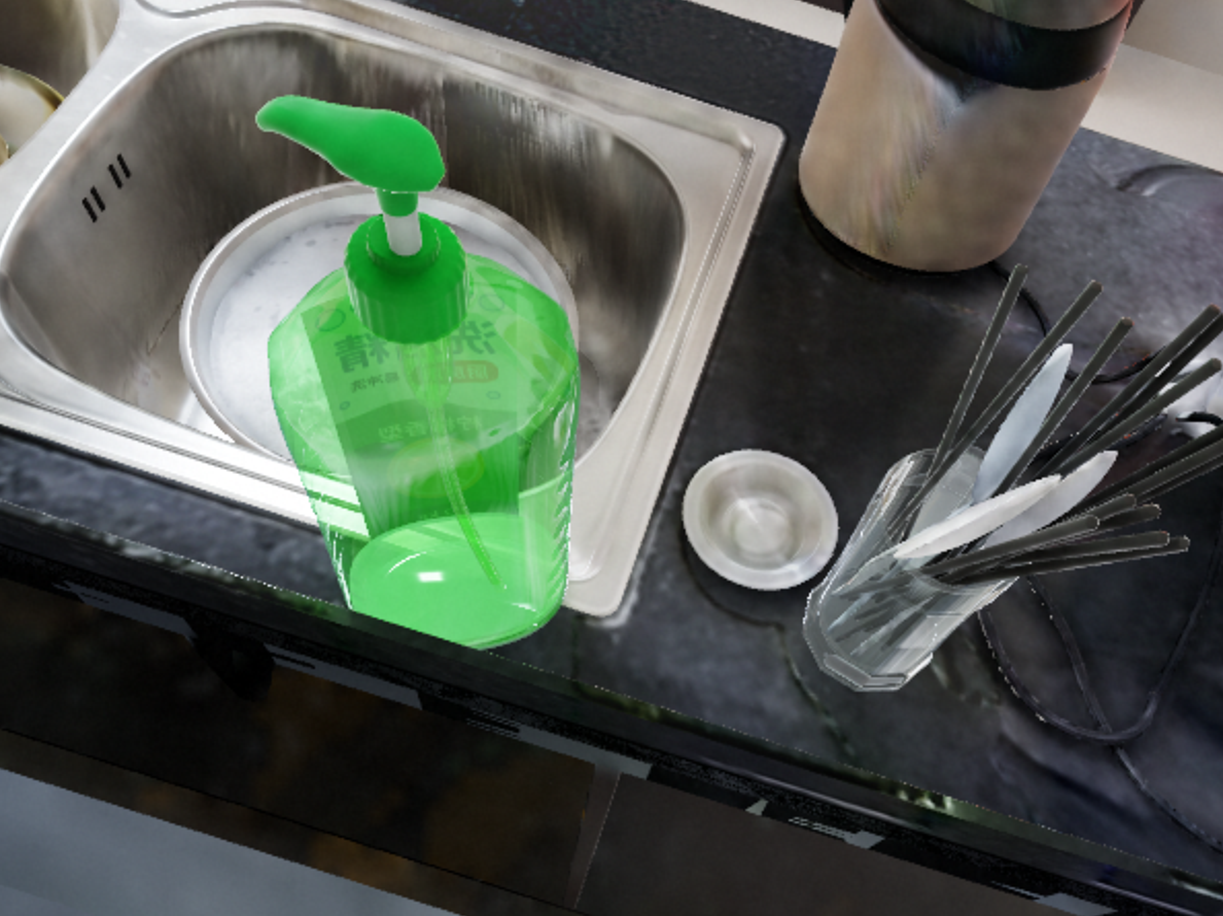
Could you figure out which of the small round saucer and the white utensil located at (968,530) is farther away?
Answer: the small round saucer
What's the small round saucer's width? Use centimeters.
Answer: ~8.7 cm
The white utensil located at (968,530) from the green dish soap bottle located at (474,468), distance? Use centimeters.
Answer: ~17.4 cm
